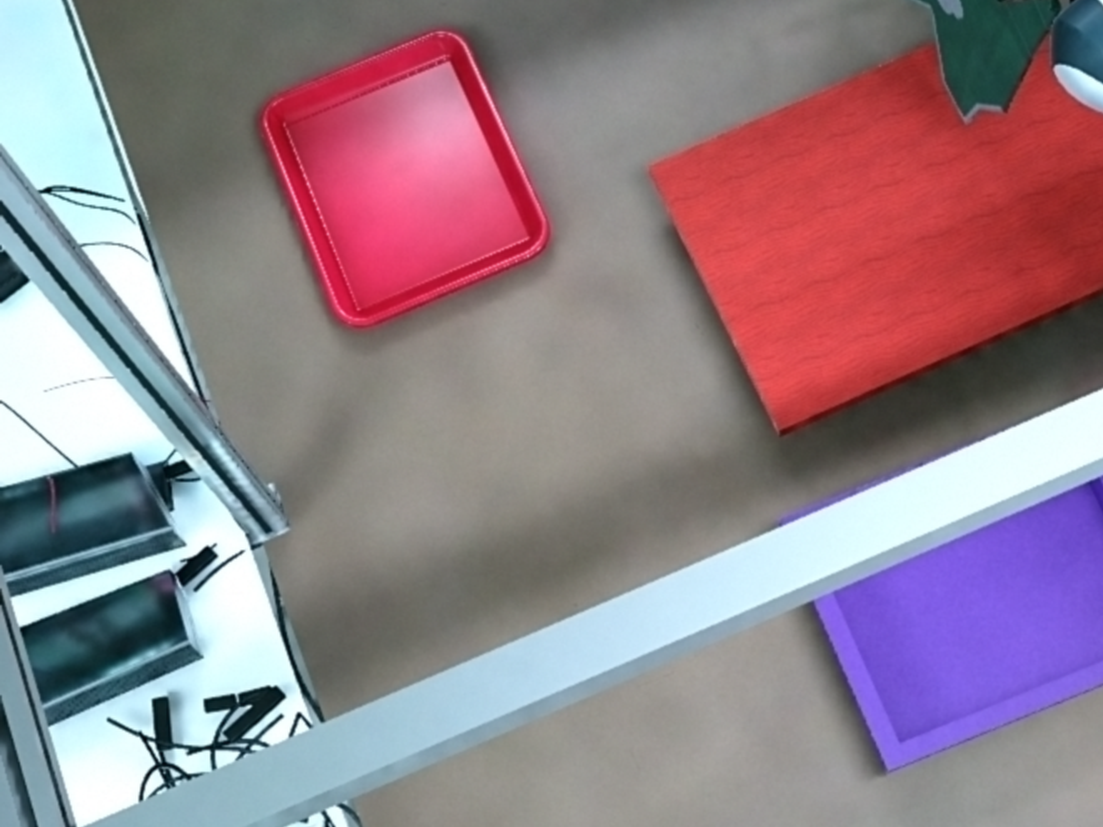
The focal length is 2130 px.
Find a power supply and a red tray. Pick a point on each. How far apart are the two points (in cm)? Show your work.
Power supply: at (97, 649), depth ≈ 230.9 cm
Red tray: at (409, 184), depth ≈ 253.8 cm
Gap across the image ≈ 61.3 cm
Depth gap = 253.8 − 230.9 = 22.9 cm
Distance = √(gap across the image² + depth gap²) = √(61.3² + 22.9²) = 65.4 cm
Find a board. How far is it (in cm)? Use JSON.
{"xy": [908, 265], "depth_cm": 235.3}
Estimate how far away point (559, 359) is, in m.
2.435
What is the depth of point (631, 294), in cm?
245.7
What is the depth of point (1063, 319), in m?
2.390
